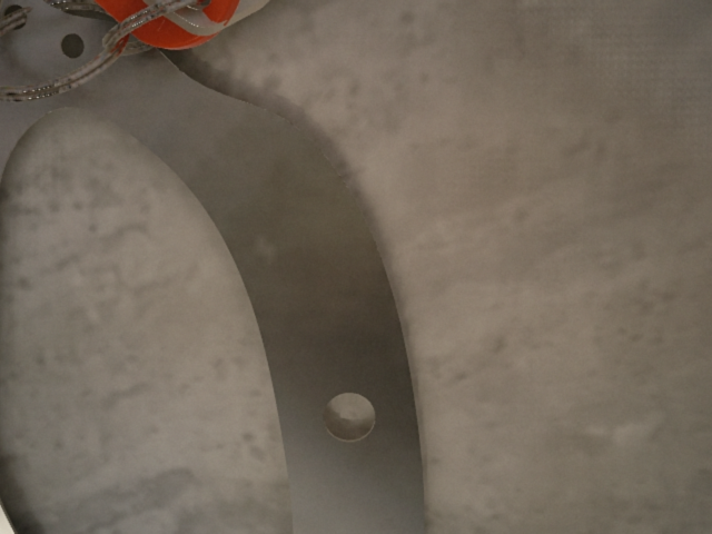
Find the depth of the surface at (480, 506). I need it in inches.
Roughly 5.7 in.
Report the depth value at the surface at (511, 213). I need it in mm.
Around 136 mm.
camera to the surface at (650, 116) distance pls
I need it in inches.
5.2 in from the camera.
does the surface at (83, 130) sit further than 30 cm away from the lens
No
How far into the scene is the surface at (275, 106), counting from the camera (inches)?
Looks like 5.2 in.
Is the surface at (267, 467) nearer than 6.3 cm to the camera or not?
No
